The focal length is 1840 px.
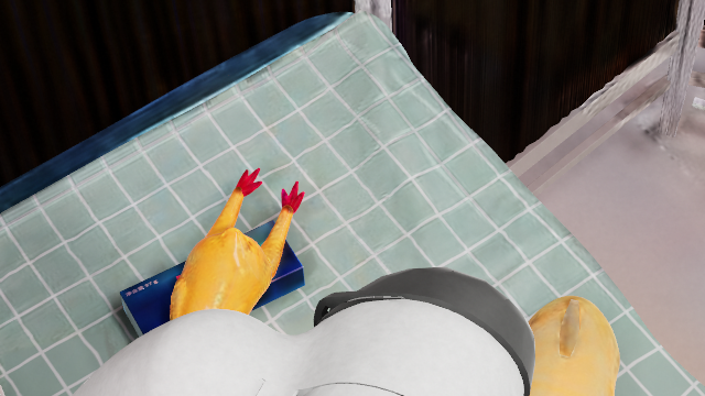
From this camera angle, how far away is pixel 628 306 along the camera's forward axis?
1.717 m

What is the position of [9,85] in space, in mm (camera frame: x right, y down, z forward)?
(-384, -126, 2055)

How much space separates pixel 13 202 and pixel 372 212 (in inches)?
14.00

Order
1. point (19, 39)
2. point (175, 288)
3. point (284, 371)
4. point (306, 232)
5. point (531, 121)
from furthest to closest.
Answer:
1. point (531, 121)
2. point (19, 39)
3. point (306, 232)
4. point (175, 288)
5. point (284, 371)

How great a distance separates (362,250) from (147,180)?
232 millimetres

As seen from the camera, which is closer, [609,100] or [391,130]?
[391,130]

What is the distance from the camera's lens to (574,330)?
5.225 feet

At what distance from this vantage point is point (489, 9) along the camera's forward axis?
6.982ft

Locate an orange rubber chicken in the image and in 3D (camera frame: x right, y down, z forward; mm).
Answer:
[242, 271], at (-98, 66, 1649)

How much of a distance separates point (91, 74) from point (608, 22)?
0.713 metres

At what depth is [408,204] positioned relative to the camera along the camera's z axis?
178.7 centimetres

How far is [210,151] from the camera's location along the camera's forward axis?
6.025 feet

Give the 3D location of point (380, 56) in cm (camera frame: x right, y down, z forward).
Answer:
(2.9, -14.6, 188.9)

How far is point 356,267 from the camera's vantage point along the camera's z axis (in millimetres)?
1751

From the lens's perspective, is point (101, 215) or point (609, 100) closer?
point (101, 215)

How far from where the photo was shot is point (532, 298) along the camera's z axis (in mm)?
1729

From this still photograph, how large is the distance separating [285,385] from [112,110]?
3.966 feet

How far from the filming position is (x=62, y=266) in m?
1.766
